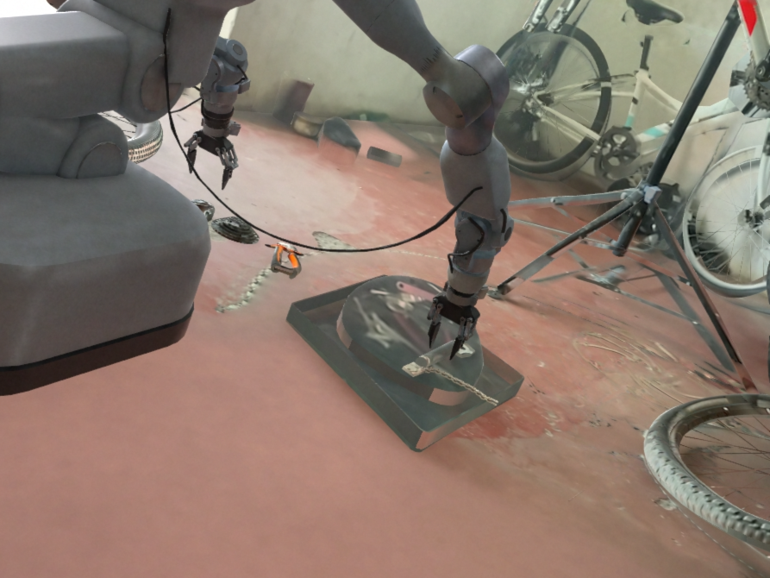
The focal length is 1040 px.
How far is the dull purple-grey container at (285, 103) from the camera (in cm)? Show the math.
Real span ≈ 17.6 cm
Edges: (278, 119), (300, 75)
Apparent span = √((300 - 278)² + (119 - 75)²) = 49 px
Distance = focal length × real span / apparent span = 1040 × 17.6 / 49 = 373.6 cm
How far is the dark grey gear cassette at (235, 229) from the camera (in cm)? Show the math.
Real span ≈ 11.9 cm
Edges: (214, 219), (258, 241)
Apparent span = √((258 - 214)² + (241 - 219)²) = 49 px
Distance = focal length × real span / apparent span = 1040 × 11.9 / 49 = 252.6 cm
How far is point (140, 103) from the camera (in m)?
1.656
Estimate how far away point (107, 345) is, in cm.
155.7
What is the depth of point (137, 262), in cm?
152.9
